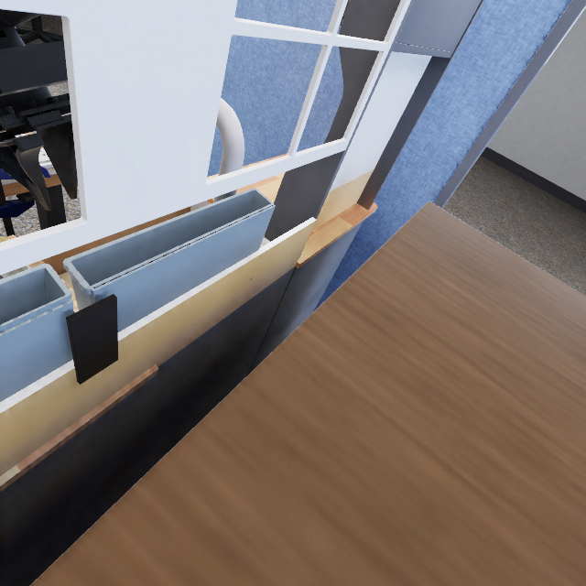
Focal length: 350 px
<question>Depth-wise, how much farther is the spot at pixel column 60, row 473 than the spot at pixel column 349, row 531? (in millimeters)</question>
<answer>174 millimeters.</answer>
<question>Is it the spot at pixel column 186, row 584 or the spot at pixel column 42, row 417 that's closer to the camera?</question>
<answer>The spot at pixel column 186, row 584.</answer>
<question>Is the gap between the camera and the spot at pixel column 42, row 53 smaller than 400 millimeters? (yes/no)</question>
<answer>Yes.</answer>
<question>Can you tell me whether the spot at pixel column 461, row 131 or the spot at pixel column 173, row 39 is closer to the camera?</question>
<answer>The spot at pixel column 173, row 39.</answer>
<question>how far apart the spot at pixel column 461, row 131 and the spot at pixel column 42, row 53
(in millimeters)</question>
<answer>785 millimeters.</answer>
